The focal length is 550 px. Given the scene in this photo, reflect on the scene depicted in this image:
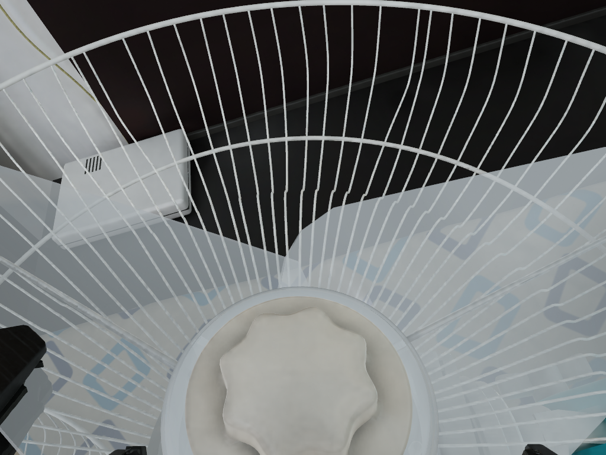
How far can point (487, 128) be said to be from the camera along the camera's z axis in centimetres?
61.4

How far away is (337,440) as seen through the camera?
11.9 cm

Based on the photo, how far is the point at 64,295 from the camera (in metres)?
0.185

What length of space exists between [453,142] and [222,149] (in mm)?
379

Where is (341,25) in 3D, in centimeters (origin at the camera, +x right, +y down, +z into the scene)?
(4.5, -23.4, 63.6)

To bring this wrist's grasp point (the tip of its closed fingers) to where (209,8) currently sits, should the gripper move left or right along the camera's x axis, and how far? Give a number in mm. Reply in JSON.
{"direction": "left", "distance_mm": 106}

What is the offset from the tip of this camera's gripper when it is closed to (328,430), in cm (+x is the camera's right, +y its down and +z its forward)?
(0.2, 0.2, 2.6)

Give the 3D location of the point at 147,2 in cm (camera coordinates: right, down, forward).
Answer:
(-16.5, -23.8, 58.1)

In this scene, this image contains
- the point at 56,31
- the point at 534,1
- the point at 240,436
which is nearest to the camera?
the point at 240,436

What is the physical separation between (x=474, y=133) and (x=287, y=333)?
53.8cm

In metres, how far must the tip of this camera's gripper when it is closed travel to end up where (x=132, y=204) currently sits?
0.224

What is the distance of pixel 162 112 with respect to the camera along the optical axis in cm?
69.5

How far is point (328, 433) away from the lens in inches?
4.69

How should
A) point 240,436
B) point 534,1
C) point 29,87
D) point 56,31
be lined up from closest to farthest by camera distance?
point 240,436 < point 29,87 < point 56,31 < point 534,1

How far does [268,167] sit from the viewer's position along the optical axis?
0.665 metres

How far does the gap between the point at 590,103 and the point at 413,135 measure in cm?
19.1

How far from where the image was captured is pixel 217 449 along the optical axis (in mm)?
131

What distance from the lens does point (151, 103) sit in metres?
0.323

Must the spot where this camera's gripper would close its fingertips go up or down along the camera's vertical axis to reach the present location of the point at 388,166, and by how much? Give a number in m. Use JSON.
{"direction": "up", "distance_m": 0.111}

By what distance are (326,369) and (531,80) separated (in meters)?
0.612

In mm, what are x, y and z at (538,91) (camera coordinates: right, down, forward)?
(270, -156, 627)

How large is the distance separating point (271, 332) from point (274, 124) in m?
0.599

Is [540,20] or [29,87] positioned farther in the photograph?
[540,20]

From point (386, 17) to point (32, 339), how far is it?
581 mm

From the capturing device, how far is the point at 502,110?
2.047 feet

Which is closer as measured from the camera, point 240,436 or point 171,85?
point 240,436

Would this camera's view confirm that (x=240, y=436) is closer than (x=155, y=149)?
Yes
